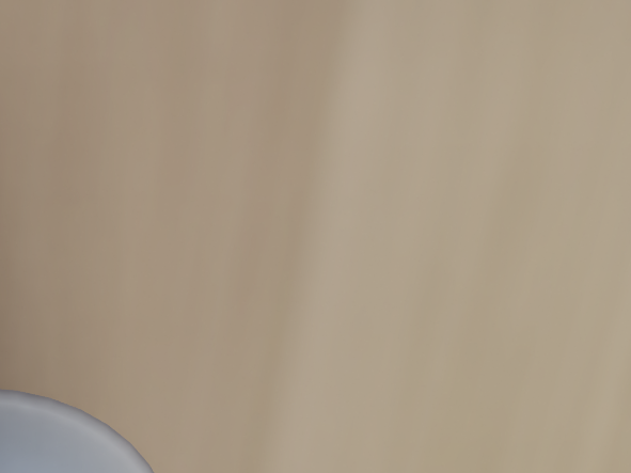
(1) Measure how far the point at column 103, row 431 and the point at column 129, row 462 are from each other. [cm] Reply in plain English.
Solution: Around 0.7 cm.
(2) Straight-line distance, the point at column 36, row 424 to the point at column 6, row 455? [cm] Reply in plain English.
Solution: Estimated: 0.7 cm.
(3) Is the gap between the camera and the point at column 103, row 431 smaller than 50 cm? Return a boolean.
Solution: true
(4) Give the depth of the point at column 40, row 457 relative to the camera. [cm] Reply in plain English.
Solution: Around 25.6 cm.
